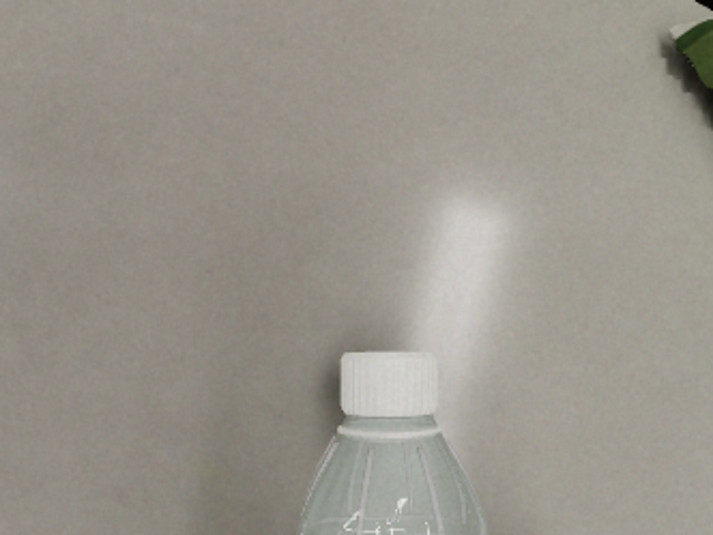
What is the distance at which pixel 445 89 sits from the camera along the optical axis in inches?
8.17

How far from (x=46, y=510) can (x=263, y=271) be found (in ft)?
0.441

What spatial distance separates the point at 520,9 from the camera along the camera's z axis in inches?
8.66

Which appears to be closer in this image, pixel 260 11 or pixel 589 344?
pixel 589 344

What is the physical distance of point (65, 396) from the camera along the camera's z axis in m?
0.175

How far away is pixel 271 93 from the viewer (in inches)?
7.99

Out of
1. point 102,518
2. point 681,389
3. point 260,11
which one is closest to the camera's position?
point 102,518

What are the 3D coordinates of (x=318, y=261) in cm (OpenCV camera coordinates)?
(-1.4, -0.2, 19.0)

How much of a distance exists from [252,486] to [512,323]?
116mm

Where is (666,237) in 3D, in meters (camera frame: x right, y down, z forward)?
(0.139, -0.017, 0.201)

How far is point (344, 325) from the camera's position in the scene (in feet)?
0.609

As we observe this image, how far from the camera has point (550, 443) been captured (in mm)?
181

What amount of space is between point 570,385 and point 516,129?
10.8 centimetres

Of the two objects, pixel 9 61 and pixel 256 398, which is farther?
pixel 9 61

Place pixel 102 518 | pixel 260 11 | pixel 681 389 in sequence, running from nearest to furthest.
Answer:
pixel 102 518
pixel 681 389
pixel 260 11

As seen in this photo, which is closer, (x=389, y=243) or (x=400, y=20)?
(x=389, y=243)

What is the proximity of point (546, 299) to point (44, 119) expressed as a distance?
0.232 m

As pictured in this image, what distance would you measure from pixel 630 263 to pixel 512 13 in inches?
5.10

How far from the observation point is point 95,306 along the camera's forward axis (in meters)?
0.182

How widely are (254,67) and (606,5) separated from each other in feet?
0.604

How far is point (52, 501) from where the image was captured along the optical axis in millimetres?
165

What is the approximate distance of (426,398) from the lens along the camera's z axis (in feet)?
0.463

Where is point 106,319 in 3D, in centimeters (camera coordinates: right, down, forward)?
(-9.7, 1.8, 18.1)
